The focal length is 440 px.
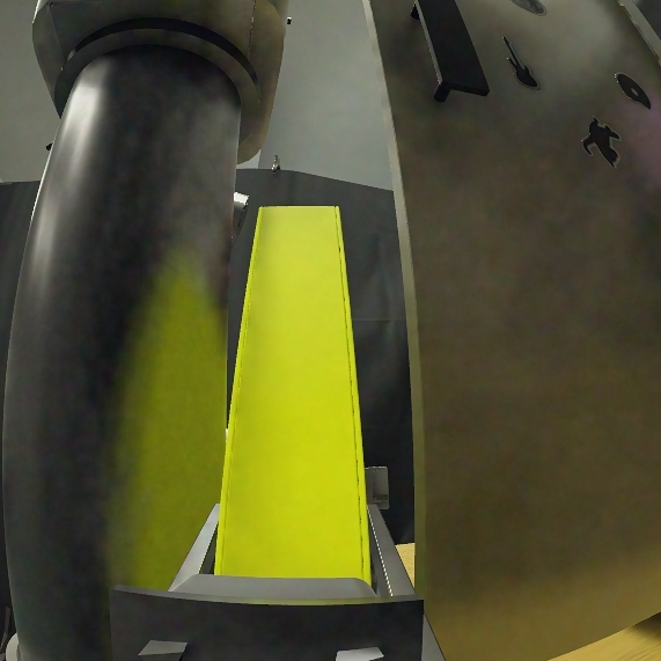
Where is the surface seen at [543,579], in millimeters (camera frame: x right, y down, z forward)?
(114, 128, 184)

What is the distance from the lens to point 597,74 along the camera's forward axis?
30.0 centimetres

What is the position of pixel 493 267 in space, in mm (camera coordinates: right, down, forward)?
(87, -34, 222)

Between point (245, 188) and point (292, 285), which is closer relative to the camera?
point (292, 285)

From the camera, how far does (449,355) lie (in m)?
0.205

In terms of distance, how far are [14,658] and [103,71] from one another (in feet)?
1.208

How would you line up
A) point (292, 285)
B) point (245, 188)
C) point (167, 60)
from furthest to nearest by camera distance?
point (245, 188) > point (167, 60) > point (292, 285)

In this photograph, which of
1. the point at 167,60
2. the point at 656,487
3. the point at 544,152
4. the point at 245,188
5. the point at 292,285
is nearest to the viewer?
the point at 292,285

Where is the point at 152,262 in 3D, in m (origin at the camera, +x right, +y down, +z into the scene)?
(-0.089, -0.035, 0.204)

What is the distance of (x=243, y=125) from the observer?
0.330 metres

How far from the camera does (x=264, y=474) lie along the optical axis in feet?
0.385

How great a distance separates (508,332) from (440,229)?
6.4cm

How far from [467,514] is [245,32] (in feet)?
1.055

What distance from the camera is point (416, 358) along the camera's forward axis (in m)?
0.207

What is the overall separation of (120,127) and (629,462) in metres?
0.353

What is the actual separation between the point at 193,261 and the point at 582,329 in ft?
0.725

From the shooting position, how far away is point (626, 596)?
0.617 ft

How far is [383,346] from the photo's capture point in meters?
1.519

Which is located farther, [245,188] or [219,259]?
[245,188]

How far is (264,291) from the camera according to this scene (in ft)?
0.557

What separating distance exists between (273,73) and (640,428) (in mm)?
352

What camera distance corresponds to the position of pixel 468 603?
176 millimetres

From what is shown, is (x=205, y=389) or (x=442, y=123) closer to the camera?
(x=205, y=389)
